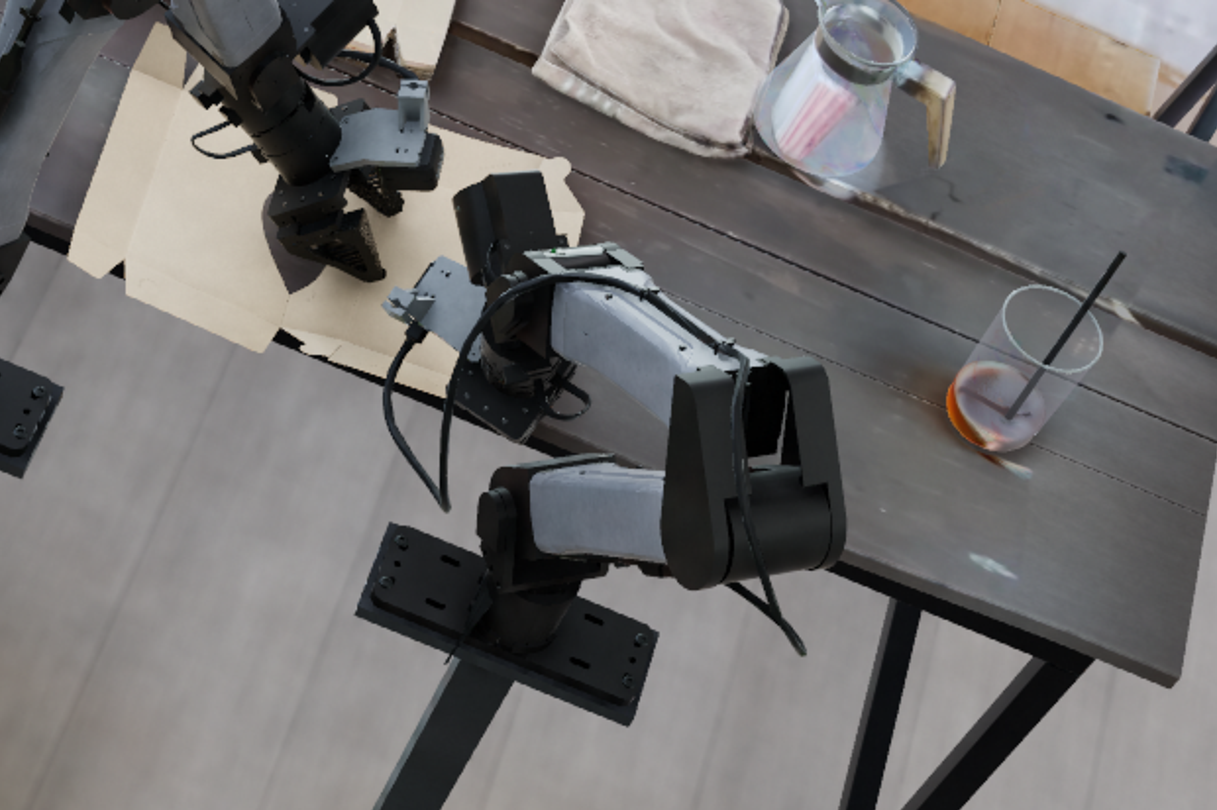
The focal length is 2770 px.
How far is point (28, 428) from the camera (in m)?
1.928
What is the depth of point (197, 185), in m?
2.110
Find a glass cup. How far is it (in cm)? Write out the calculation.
Position in the image: (1005, 371)
Opposite edges: (975, 444), (1073, 297)
Size in pixels = √((1073 − 975)² + (444 − 297)²) = 177 px
Real size ≈ 13.3 cm
Distance = focal length × real size / size in pixels = 2770 × 13.3 / 177 = 208.1 cm
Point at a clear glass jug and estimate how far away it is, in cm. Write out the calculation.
Position in the image: (811, 73)
Opposite edges: (759, 88), (955, 88)
Size in pixels = 955 − 759 = 196 px
Real size ≈ 16.3 cm
Distance = focal length × real size / size in pixels = 2770 × 16.3 / 196 = 230.4 cm
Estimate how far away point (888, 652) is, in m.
2.721
